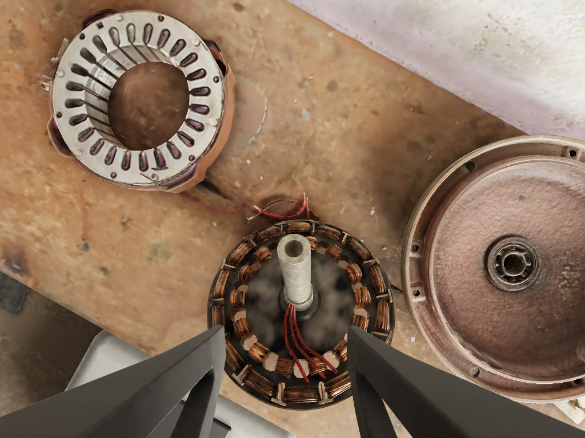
(1) Depth check: which is nearer the camera, the grey stator core ring seen at (97,41) or the copper wound motor stator seen at (292,292)?
Solution: The copper wound motor stator.
(2) the spot at pixel (132,425) or the spot at pixel (315,431) nearer to camera
Solution: The spot at pixel (132,425).
(3) If I'm looking through this camera, how far away is the spot at pixel (388,386) in cm?
Solution: 6.3 centimetres.
